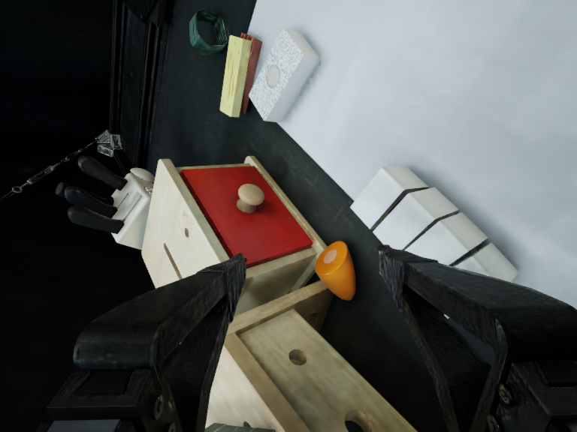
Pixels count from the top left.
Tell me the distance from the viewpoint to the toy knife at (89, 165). roughly 33.3 cm
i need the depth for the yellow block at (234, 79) roughly 31.0 cm
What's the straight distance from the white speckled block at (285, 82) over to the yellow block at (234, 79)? roughly 8.0 cm
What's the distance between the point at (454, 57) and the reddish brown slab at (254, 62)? roughly 19.5 cm
